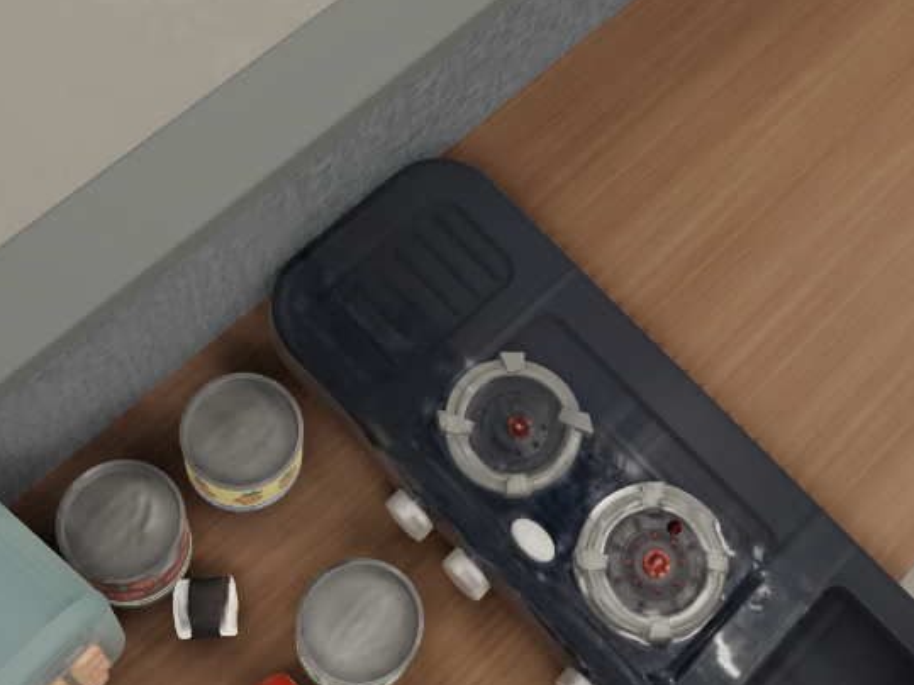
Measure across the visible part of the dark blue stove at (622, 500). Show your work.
True size ~ 16.4 cm
Edges: (513, 610), (718, 405)
Size in pixels = sqrt((718 - 513)**2 + (610 - 405)**2) = 290 px
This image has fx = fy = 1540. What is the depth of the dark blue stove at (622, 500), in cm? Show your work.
Depth = focal length * true size / size in pixels = 1540 * 16.4 / 290 = 87.1 cm
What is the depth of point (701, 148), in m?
1.008
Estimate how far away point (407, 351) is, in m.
0.871
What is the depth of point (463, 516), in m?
0.837
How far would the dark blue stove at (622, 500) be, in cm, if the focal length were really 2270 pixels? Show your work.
Depth = focal length * true size / size in pixels = 2270 * 16.4 / 290 = 128.4 cm
